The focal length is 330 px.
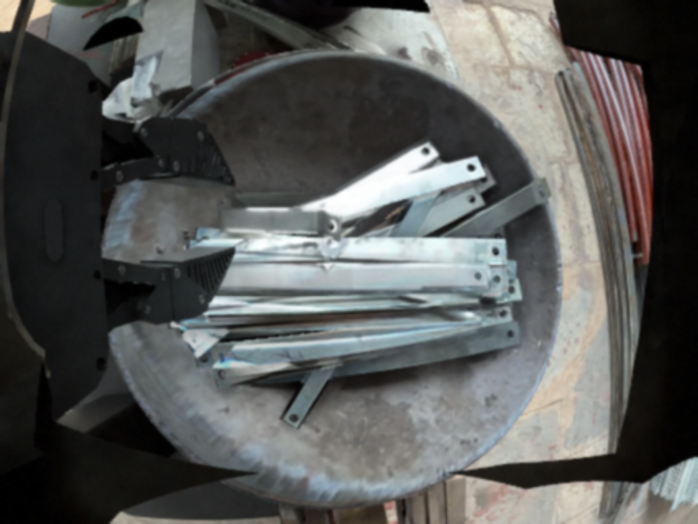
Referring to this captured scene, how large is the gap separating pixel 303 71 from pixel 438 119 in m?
0.111

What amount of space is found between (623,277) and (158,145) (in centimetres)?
145.4

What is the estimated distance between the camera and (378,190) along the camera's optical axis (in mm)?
236

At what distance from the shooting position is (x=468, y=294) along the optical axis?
0.732ft

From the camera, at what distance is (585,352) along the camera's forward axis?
39.45 inches

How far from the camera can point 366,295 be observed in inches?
8.87

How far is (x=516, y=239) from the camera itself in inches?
9.68

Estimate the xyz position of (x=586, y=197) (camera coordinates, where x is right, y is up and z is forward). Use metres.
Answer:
(0.916, 0.249, 1.041)

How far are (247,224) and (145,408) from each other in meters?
0.153

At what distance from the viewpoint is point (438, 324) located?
0.230 meters

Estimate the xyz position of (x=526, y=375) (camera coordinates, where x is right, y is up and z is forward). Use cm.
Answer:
(13.6, -8.7, 22.0)

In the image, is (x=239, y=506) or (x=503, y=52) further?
(x=503, y=52)

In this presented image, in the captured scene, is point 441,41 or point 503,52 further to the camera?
point 503,52

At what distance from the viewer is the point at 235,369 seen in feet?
0.779

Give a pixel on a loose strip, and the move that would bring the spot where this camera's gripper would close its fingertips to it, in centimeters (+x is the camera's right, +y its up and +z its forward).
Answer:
(394, 254), offset (11.5, -2.3, 2.8)

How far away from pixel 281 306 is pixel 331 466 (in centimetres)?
13.5

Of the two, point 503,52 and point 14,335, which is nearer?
point 14,335

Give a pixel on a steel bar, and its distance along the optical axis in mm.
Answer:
(633, 321), 968 mm

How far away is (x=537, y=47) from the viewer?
1.078 m

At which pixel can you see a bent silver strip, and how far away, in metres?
[280,219], 0.228 metres
